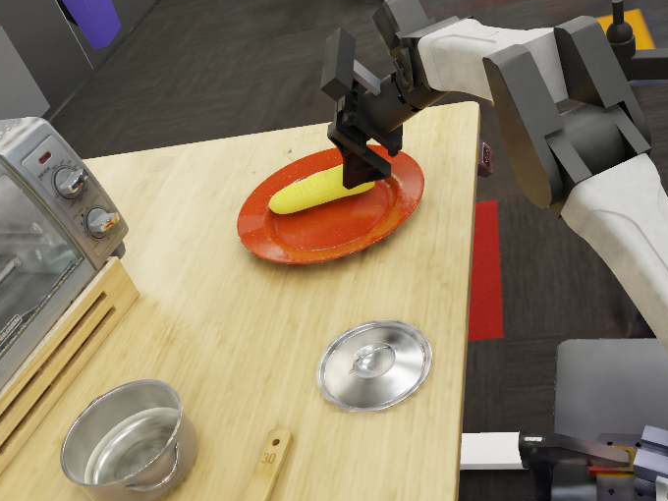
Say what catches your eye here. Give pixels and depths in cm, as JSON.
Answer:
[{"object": "wooden slotted stand", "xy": [110, 282], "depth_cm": 89.6}, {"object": "silver pot lid", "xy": [376, 358], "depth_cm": 73.9}]

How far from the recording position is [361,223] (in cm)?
92.6

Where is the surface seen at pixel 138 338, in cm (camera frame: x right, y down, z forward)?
(-23.6, 10.6, 87.8)

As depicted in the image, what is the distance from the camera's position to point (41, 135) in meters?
0.837

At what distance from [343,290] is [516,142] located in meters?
0.340

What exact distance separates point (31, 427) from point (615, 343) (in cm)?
64.7

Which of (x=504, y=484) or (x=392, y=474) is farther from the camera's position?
(x=504, y=484)

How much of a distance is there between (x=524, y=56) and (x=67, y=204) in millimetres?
562

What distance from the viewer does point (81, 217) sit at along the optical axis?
2.833 ft

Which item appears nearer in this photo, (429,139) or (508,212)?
(429,139)

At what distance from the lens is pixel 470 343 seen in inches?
71.91

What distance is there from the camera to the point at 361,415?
69.0cm

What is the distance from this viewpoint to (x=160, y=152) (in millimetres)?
1255

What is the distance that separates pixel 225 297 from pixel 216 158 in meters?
0.361

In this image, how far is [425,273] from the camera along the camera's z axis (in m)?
0.820

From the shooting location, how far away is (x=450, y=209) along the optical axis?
899mm

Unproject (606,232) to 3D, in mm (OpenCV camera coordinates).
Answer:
(199, -13, 515)

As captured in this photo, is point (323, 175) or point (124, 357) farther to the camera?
point (323, 175)
